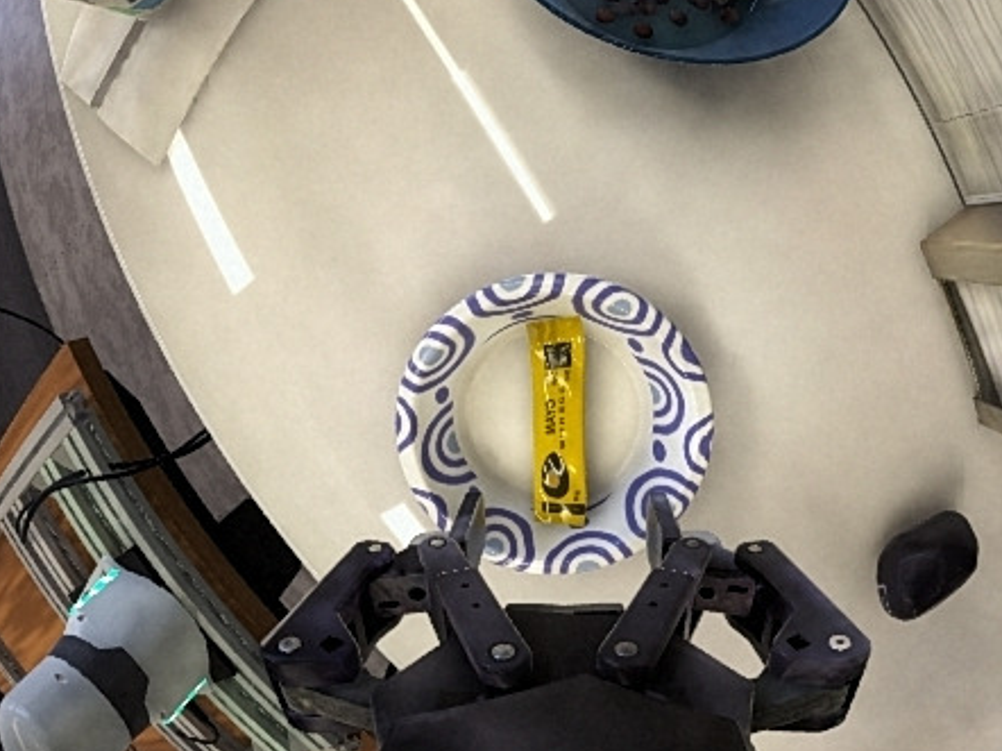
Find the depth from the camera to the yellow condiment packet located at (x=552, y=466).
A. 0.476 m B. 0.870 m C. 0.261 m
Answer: C
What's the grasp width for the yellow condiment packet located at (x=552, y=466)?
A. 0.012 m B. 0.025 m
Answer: B
